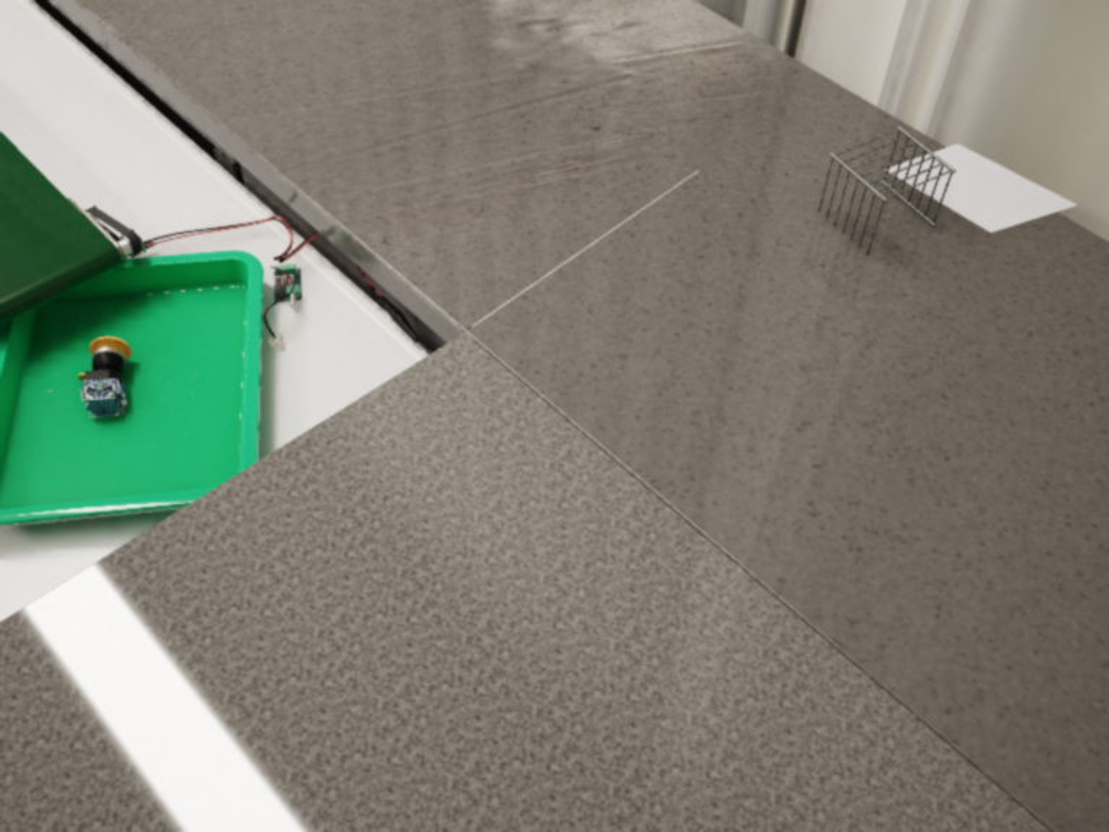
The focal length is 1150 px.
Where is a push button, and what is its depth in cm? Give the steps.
Pixel: (101, 397)
Edge pixels: (79, 375), (122, 378)
Apparent span = sqrt((122 - 79)^2 + (378 - 375)^2) = 43 px
Real span ≈ 4.0 cm
Depth = focal length * real span / apparent span = 1150 * 4.0 / 43 = 107.0 cm
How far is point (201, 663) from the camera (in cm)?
82.3
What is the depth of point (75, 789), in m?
0.763
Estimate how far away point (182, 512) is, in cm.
90.5
